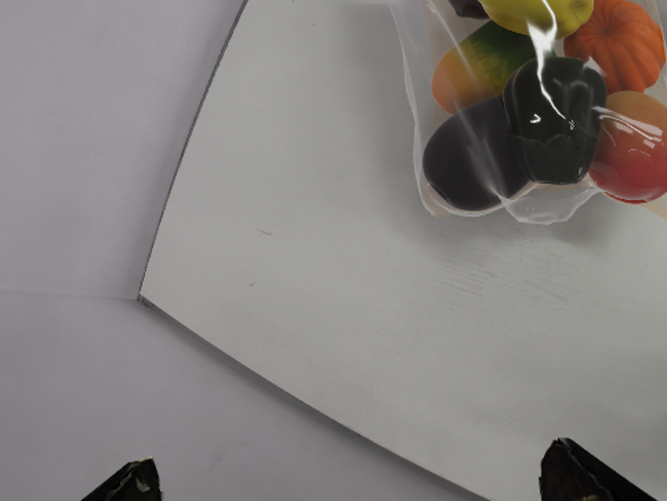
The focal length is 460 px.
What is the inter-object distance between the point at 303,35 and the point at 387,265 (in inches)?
12.49

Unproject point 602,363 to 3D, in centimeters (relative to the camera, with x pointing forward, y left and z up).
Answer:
(33.4, -22.9, -9.7)

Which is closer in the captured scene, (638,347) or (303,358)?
(638,347)

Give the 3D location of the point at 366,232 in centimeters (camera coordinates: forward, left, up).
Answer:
(46.0, -3.3, 1.8)

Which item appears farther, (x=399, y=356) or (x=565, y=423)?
(x=399, y=356)

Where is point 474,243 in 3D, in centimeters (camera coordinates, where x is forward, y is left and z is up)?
(40.5, -12.9, 0.6)

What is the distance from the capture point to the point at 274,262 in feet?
1.68

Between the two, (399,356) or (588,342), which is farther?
(399,356)

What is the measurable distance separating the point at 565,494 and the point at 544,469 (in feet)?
0.04

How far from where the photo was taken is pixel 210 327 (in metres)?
0.55

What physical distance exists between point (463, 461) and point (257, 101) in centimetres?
47.7

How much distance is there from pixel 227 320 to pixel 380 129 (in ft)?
0.94

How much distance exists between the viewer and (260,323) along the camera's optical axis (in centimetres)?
51.1

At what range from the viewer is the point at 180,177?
61.1cm

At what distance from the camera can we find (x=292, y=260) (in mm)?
500

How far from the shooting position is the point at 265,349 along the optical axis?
0.50 metres

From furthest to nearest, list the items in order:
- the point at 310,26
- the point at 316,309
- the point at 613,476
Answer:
1. the point at 310,26
2. the point at 316,309
3. the point at 613,476

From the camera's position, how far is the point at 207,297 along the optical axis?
55.6cm

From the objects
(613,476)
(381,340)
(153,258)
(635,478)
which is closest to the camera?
(613,476)

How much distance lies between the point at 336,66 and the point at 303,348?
32.2 centimetres

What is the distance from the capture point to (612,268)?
0.34 m

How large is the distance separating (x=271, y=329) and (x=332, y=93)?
0.908ft

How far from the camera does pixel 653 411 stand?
1.000 feet
